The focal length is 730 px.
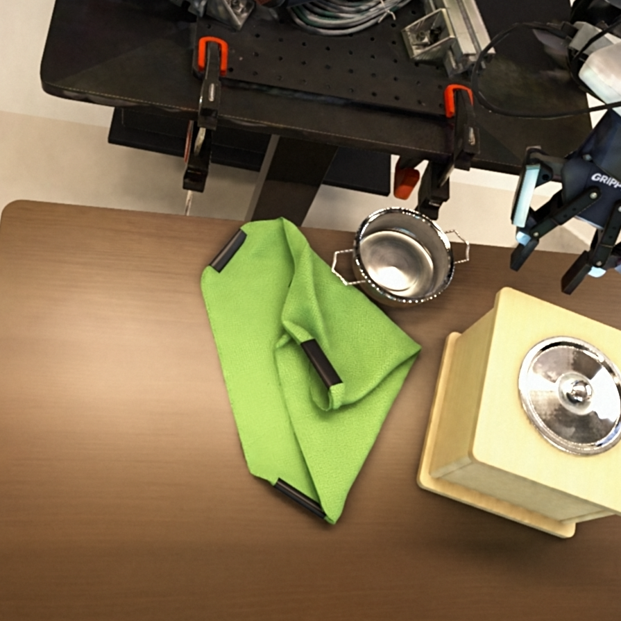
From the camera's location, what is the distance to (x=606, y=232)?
0.59 m

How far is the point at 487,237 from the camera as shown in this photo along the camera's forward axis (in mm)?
1662

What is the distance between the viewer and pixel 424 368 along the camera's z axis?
2.230ft

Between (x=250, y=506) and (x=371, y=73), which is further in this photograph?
(x=371, y=73)

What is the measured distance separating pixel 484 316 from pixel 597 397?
4.46 inches

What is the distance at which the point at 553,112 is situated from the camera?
0.47 meters

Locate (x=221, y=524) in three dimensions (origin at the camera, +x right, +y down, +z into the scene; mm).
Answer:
(-70, 169, 583)

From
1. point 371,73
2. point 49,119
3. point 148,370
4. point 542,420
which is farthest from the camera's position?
point 49,119

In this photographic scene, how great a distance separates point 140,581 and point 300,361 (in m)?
0.22

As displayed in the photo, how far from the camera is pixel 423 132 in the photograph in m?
0.78

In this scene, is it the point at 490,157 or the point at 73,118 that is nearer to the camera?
the point at 490,157

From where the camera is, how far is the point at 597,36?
485 mm

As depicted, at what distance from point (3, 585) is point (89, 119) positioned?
1.19 m

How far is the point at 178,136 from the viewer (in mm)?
1346

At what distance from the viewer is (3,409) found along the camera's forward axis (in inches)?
22.64

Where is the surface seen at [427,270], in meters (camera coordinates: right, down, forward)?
(0.115, -0.040, 0.721)

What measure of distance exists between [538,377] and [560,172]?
0.16 m
